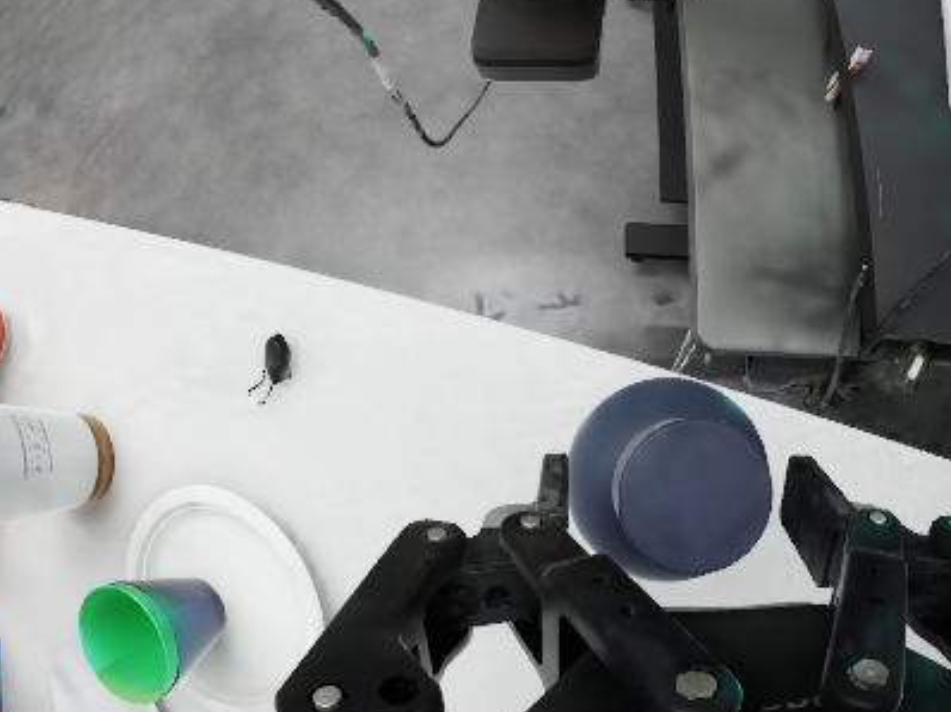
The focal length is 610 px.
Q: To aim straight at the surface at (168, 560), how far up or down in the gripper frame should the gripper travel? Measure in inches. Answer in a sentence.
A: To bring the jaws onto the surface at (168, 560) vertically in the wrist view, the gripper should travel 6 inches down.
Q: Work out how much the end effector should move sideways and vertically to point at the green cup @ (144, 660). Measure in inches. Answer in a sentence.
A: The planar move that aligns the end effector with the green cup @ (144, 660) is 13 inches left and 8 inches down.
Q: How should I move — left/right, up/down — so the gripper aims at the surface at (287, 617)? Measure in inches. Answer in a sentence.
A: The in-plane displacement between the gripper axis and the surface at (287, 617) amounts to 9 inches left and 7 inches down.
